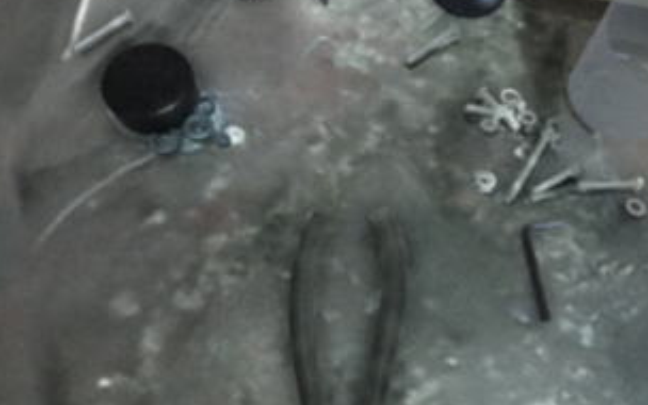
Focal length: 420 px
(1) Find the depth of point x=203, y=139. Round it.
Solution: about 23 cm
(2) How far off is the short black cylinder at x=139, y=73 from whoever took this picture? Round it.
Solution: about 23 cm
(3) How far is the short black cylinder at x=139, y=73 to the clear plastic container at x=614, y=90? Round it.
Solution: about 23 cm
